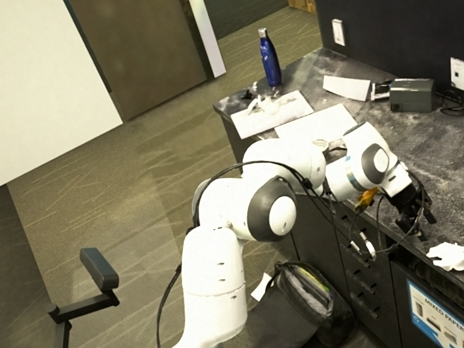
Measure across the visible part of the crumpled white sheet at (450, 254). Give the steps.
True size ≈ 7.1 cm
Endpoints: (447, 271), (453, 244)
Apparent size = sqrt((453 - 447)^2 + (271 - 244)^2) = 28 px
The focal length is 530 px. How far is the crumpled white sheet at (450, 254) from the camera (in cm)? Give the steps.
Distance from the camera = focal length * true size / apparent size = 530 * 7.1 / 28 = 134.4 cm
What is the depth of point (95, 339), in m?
2.67
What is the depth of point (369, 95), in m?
2.14
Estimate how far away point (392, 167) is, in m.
1.30
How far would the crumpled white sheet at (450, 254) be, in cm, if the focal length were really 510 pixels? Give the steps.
Distance from the camera = focal length * true size / apparent size = 510 * 7.1 / 28 = 129.3 cm
